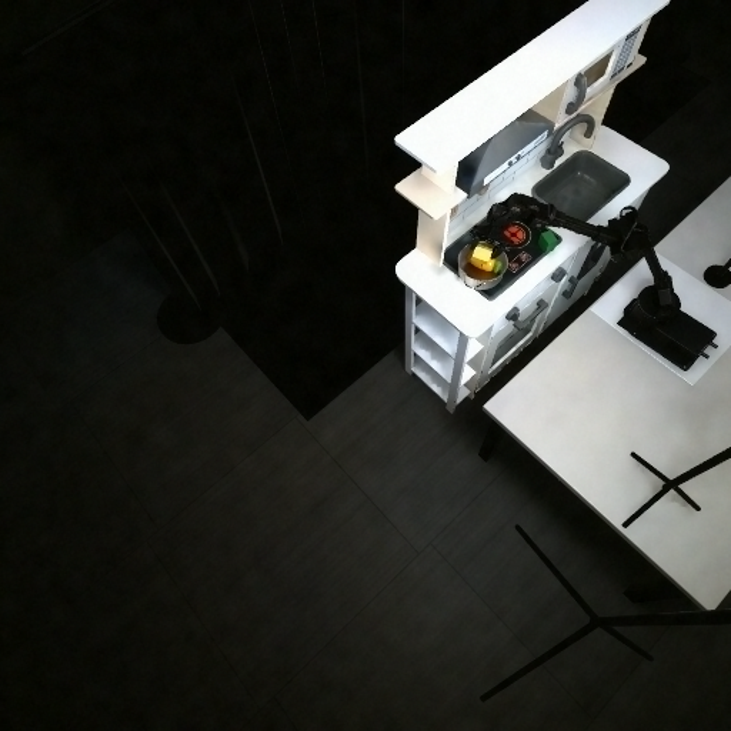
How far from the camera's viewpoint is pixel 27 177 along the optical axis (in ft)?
6.06

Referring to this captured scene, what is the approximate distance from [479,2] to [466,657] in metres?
2.28

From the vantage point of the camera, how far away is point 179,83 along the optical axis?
4.767 feet

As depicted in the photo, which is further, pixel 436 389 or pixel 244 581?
pixel 436 389

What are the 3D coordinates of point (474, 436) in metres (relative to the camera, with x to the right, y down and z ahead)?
(0.358, 0.231, 1.765)

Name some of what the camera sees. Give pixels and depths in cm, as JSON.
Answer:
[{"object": "silver metal pot", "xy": [480, 276], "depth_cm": 136.9}, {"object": "tap spout", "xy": [566, 129], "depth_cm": 141.3}, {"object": "oven door", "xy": [496, 356], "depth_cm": 167.9}, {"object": "microwave door", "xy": [617, 53], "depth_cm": 120.5}]

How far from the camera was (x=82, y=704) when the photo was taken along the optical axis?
1499mm

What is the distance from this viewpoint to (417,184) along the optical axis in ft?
3.85

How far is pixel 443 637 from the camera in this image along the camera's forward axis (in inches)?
59.61

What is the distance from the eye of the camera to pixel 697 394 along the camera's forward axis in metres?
1.33

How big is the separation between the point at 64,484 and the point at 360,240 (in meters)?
1.37

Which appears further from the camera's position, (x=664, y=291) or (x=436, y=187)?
(x=664, y=291)

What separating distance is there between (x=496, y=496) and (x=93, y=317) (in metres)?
1.61

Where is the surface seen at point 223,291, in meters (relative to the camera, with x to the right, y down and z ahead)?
(-0.547, -0.283, 2.076)

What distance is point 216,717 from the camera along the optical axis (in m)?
1.47

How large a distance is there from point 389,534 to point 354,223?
4.012 ft

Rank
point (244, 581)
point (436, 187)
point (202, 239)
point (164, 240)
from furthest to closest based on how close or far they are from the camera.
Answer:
point (202, 239) → point (164, 240) → point (244, 581) → point (436, 187)

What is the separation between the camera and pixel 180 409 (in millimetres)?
1877
